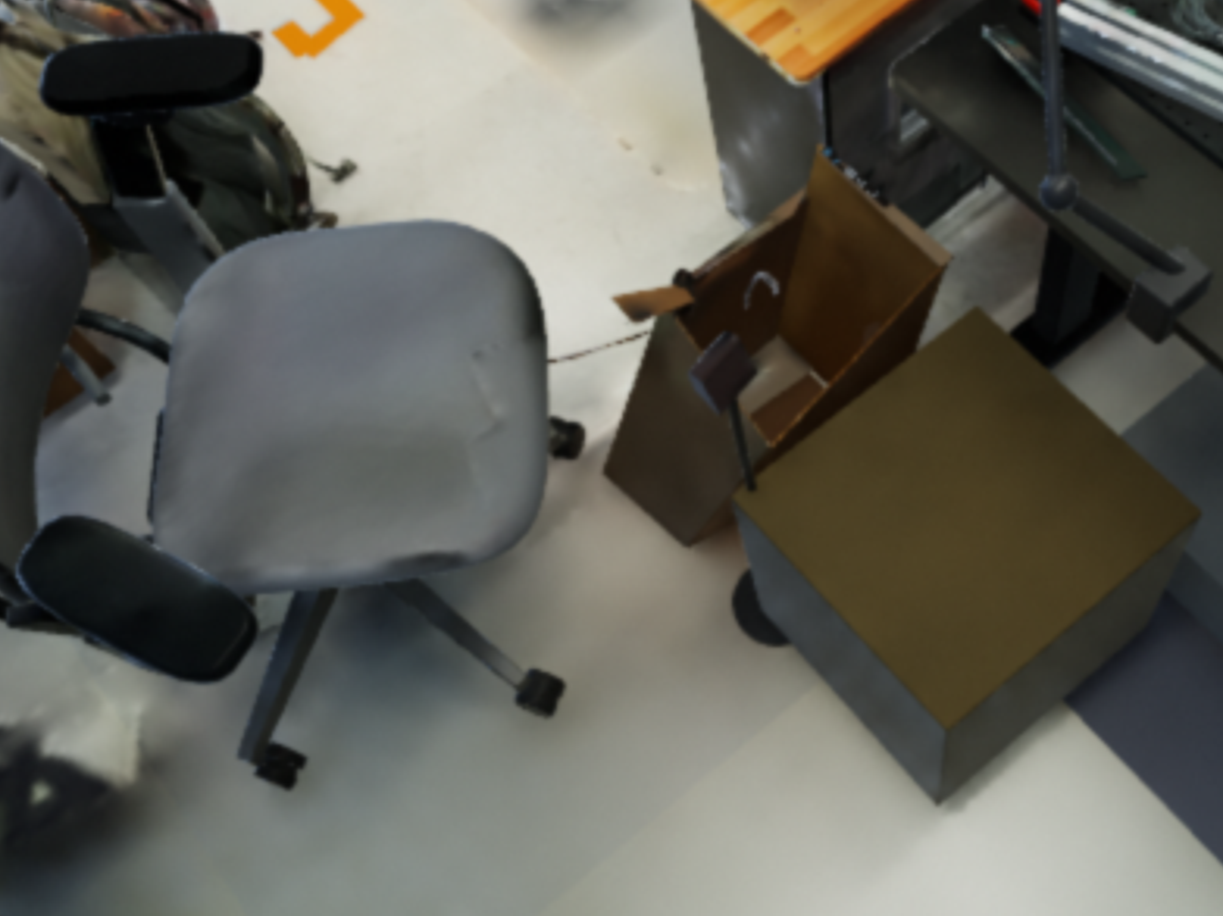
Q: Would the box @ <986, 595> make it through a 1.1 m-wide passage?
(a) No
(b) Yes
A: (b) Yes
